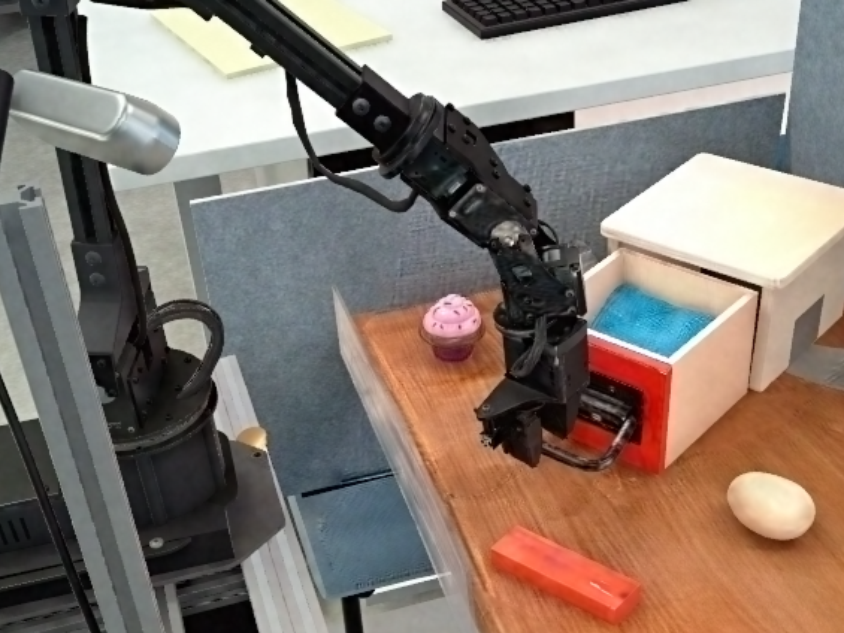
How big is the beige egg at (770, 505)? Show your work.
Actual span ≈ 5.5 cm
Edges: (730, 485), (811, 525)
Span in the image = √((811 − 730)² + (525 − 485)²) = 90 px
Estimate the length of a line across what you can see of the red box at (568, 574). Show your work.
Actual span ≈ 9.4 cm
Edges: (499, 540), (632, 607)
Span in the image = √((632 − 499)² + (607 − 540)²) = 149 px
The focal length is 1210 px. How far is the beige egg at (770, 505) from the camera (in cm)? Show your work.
Distance = focal length × actual span / span in the image = 1210 × 5.5 / 90 = 73.9 cm
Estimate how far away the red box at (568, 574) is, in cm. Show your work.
Distance = focal length × actual span / span in the image = 1210 × 9.4 / 149 = 76.3 cm
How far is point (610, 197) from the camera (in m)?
1.039
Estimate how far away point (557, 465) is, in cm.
83.8
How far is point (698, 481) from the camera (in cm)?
81.4
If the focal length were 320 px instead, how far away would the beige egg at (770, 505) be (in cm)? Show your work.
Distance = focal length × actual span / span in the image = 320 × 5.5 / 90 = 19.6 cm
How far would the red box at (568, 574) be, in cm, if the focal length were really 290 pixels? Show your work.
Distance = focal length × actual span / span in the image = 290 × 9.4 / 149 = 18.3 cm
